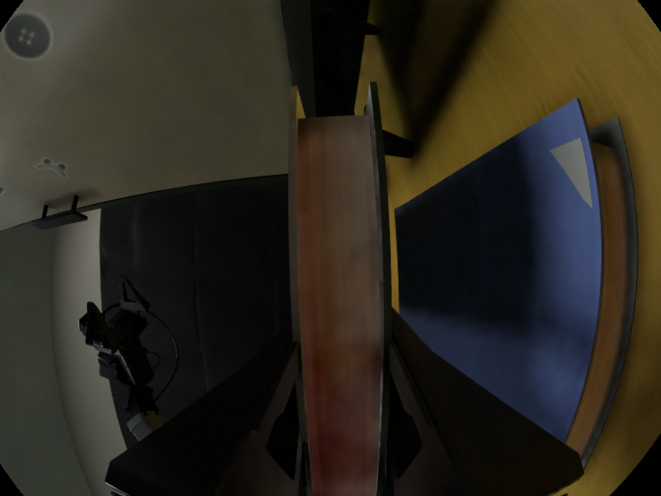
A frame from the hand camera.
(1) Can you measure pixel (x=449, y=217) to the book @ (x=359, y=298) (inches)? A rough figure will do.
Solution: 5 in
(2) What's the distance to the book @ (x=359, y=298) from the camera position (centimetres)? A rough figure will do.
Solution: 7 cm
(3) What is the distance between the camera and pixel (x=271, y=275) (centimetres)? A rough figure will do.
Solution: 107 cm
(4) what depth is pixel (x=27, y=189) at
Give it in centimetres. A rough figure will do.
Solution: 20 cm
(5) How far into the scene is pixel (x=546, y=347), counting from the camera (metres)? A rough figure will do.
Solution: 0.08 m
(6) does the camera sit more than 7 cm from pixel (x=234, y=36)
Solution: Yes
